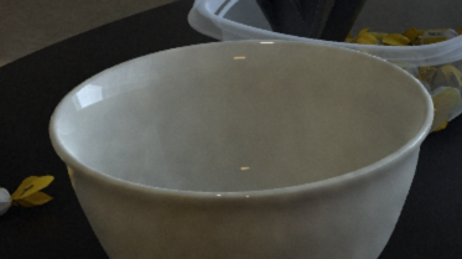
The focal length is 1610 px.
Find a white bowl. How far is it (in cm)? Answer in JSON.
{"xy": [201, 166], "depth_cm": 76.0}
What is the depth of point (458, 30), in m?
0.906
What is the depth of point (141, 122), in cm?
74.4
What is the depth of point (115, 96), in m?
0.731
